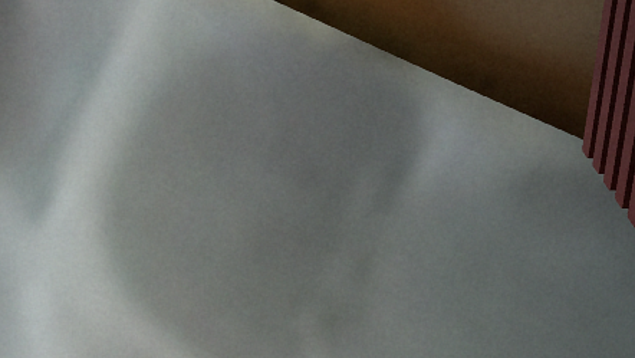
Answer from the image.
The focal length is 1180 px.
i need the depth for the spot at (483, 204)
16.8 cm.

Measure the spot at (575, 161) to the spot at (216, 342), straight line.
6.1 cm.

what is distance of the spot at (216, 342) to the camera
18.2 cm.

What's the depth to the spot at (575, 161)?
16.4 cm.

